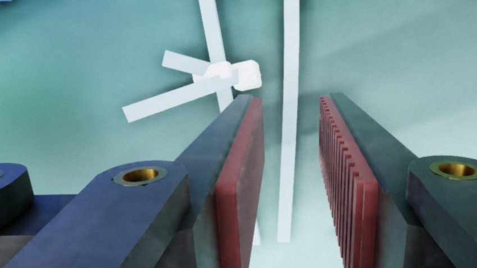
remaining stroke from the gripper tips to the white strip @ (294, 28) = 1.4 cm
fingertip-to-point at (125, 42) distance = 6.4 cm
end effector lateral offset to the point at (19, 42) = Left by 9.1 cm
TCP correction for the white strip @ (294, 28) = Right by 0.1 cm, up by 3.0 cm
